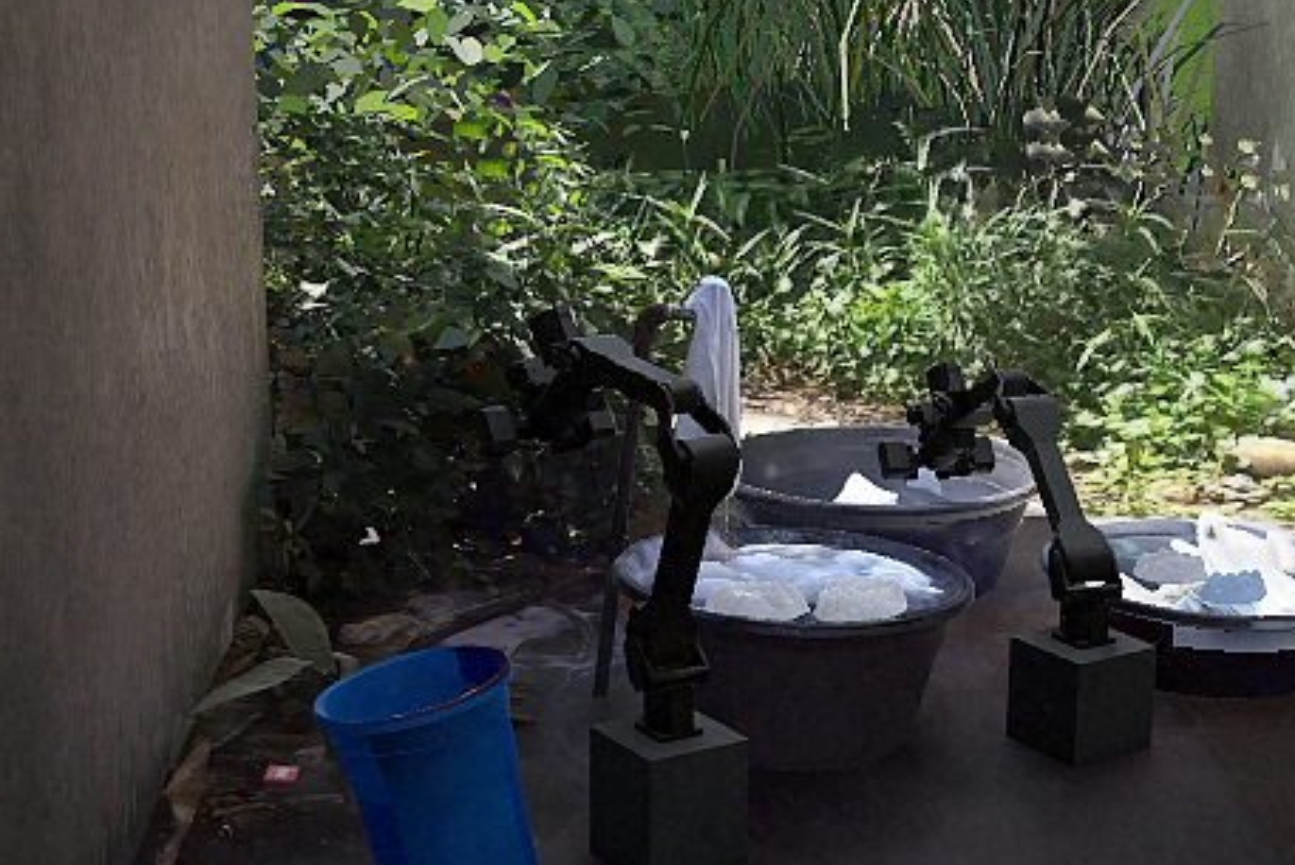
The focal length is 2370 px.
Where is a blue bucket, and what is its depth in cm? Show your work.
Position in the image: (434, 778)
Opposite edges: (354, 793), (518, 771)
Span in pixels = √((518 - 354)² + (793 - 771)²) = 165 px
True span ≈ 19.3 cm
Depth = focal length · true span / span in pixels = 2370 · 19.3 / 165 = 277.2 cm
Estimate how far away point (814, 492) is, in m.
4.114
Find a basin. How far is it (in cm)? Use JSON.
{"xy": [1228, 645], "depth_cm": 334.7}
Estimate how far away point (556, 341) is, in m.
2.949
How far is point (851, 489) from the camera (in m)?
3.995
